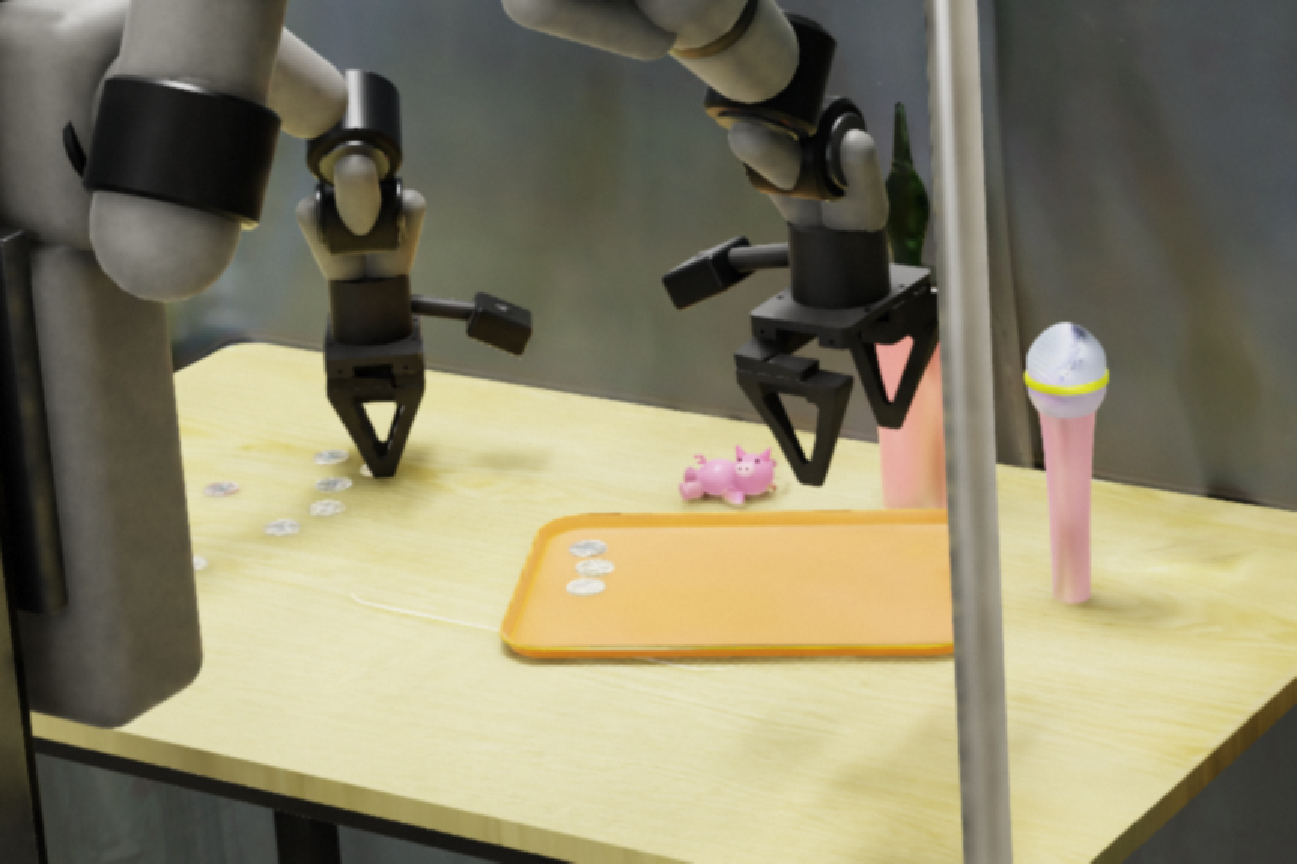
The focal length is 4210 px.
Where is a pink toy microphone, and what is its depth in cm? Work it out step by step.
Location: (1061, 372)
Endpoints: (1066, 322), (1066, 603)
Apparent span = 603 - 322 = 281 px
Actual span ≈ 18.3 cm
Distance = focal length × actual span / apparent span = 4210 × 18.3 / 281 = 274.2 cm
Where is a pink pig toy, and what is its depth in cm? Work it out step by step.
Location: (760, 479)
Endpoints: (685, 469), (774, 477)
Apparent span = √((774 - 685)² + (477 - 469)²) = 89 px
Actual span ≈ 6.3 cm
Distance = focal length × actual span / apparent span = 4210 × 6.3 / 89 = 298.0 cm
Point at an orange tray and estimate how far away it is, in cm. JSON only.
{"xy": [710, 574], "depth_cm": 269.8}
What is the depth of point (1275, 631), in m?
2.554
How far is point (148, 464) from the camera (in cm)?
233.2
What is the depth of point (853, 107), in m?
2.334
